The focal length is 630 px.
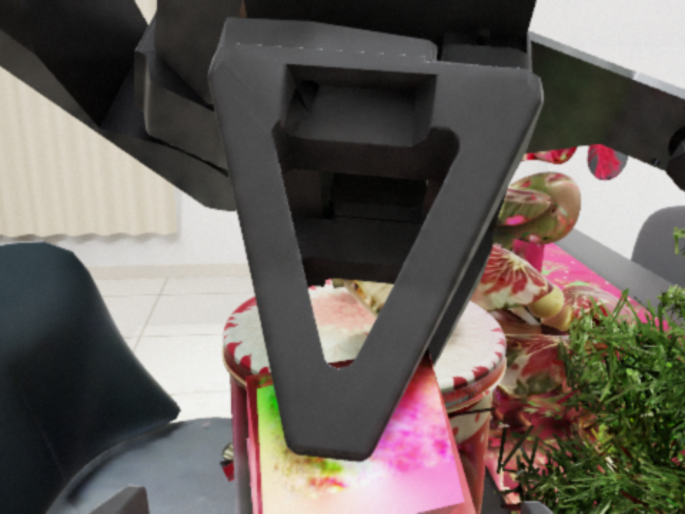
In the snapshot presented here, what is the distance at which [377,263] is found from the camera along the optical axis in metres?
0.169

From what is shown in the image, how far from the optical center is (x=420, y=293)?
0.114 m

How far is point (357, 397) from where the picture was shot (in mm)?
109

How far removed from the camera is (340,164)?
0.436 ft

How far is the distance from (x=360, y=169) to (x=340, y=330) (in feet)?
0.748

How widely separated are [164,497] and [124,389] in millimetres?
192

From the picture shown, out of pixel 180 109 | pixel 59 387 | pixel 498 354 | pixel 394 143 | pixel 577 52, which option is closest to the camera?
pixel 394 143

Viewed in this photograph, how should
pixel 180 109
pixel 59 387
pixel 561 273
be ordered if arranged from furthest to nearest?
pixel 561 273 → pixel 59 387 → pixel 180 109

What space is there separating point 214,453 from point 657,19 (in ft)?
3.443

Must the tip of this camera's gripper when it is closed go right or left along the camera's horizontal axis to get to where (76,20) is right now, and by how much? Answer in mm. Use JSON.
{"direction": "left", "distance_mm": 157}

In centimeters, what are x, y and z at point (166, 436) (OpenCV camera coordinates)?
(-29.5, 30.0, 104.6)

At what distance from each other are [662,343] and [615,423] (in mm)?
63

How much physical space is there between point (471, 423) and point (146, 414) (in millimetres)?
816

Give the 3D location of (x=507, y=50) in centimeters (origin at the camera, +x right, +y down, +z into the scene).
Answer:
(3.6, -4.5, 13.6)

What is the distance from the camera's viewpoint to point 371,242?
17.3cm

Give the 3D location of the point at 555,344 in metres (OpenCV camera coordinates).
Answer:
(0.174, 0.071, 0.509)

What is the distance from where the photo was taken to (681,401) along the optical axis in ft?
0.886

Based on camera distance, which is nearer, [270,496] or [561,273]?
[270,496]

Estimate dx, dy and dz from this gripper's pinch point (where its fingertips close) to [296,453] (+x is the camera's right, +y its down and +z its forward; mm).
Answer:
(-6, -10, 4)

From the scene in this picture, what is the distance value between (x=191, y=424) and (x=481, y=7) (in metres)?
1.037

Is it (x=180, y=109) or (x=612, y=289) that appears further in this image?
(x=612, y=289)

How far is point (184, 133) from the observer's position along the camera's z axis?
0.384m

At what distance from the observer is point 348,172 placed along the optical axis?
135mm

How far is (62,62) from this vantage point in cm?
37.3

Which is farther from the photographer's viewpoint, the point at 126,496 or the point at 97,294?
the point at 97,294

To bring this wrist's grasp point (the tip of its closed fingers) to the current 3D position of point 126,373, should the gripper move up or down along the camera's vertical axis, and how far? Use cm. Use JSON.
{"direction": "down", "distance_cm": 14.6}

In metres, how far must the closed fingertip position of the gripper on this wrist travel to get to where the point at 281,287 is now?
0.041
